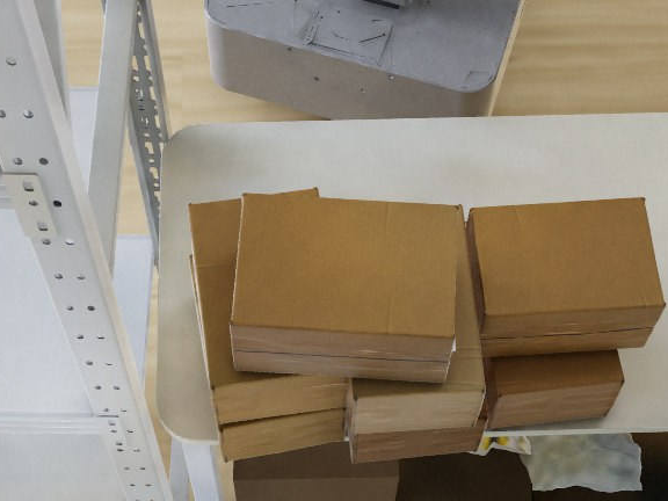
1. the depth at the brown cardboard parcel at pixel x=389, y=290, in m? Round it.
Roughly 1.2 m.
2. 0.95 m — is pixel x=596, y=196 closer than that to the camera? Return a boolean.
False
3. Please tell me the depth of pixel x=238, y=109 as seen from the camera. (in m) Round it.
Roughly 2.5 m.
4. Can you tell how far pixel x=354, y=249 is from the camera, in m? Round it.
Roughly 1.2 m.
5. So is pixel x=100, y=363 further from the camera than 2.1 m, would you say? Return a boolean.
False
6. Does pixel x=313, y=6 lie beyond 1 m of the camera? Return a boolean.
True
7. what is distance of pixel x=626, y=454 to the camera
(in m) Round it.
Roughly 1.9 m.
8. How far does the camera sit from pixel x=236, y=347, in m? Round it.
Roughly 1.2 m.
